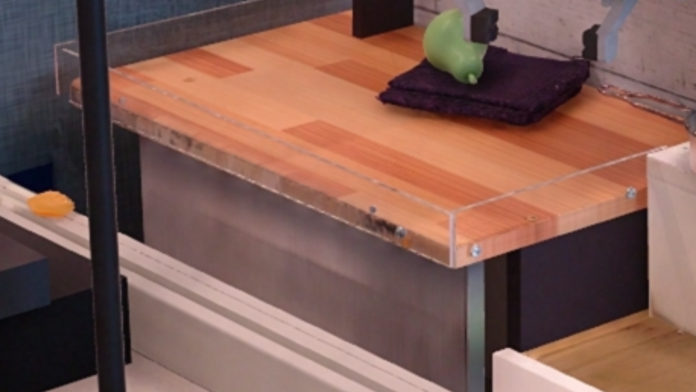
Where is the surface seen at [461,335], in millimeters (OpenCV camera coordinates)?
(63, 77, 1574)

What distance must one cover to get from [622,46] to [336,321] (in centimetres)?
25.6

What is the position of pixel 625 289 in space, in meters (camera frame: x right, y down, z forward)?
(0.159, 0.054, 1.626)

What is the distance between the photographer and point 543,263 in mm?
1579

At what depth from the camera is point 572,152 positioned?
65.64 inches

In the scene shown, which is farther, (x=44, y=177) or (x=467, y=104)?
(x=44, y=177)

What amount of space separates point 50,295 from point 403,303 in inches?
9.01

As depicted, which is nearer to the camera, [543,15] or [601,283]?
[601,283]

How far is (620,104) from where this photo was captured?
5.737ft

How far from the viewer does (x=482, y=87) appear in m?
1.740

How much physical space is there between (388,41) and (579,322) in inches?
13.33

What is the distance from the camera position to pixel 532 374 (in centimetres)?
156.2

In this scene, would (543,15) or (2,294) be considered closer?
(2,294)

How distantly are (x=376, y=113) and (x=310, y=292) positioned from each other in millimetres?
130

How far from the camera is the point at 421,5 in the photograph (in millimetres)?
1902

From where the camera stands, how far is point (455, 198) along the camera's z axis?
1600 mm

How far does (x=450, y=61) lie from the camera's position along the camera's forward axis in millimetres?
1741
